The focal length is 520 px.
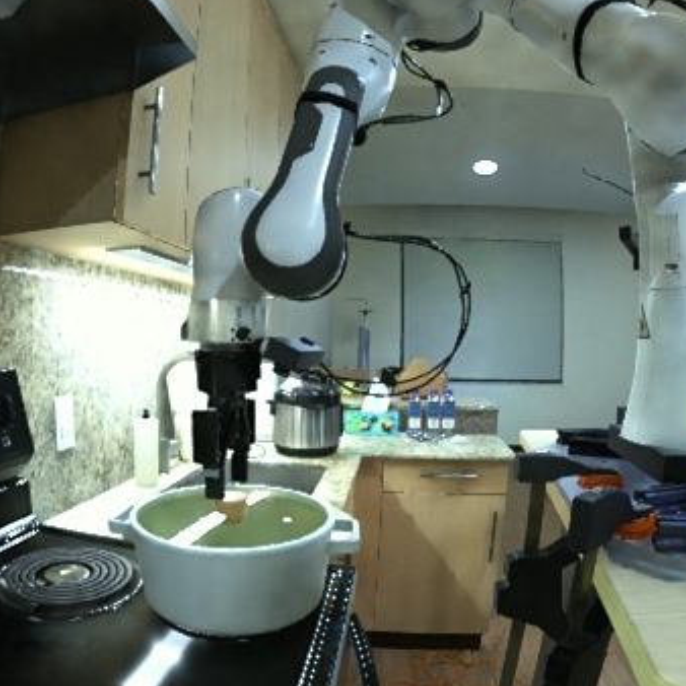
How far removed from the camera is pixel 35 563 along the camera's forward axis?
23.75 inches

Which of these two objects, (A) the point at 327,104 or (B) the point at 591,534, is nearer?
(B) the point at 591,534

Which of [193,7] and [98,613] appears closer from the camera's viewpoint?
[98,613]

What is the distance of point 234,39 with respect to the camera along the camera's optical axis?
4.175 feet

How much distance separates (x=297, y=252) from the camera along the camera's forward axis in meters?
0.460

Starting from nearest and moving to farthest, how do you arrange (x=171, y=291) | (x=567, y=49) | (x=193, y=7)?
(x=567, y=49) → (x=193, y=7) → (x=171, y=291)

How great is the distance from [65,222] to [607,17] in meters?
0.821

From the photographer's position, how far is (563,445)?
0.619 m

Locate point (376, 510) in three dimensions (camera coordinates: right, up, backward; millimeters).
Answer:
(130, -611, -1854)

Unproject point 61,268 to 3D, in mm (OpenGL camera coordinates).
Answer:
(-618, 171, -1035)

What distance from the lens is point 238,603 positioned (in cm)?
48.0

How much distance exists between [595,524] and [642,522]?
0.068 metres

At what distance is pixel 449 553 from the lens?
1.824 metres

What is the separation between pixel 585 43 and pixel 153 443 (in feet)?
4.131

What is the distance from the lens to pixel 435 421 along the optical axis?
2148mm

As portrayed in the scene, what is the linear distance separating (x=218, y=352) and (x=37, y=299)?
0.641 m

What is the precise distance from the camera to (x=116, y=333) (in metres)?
1.287
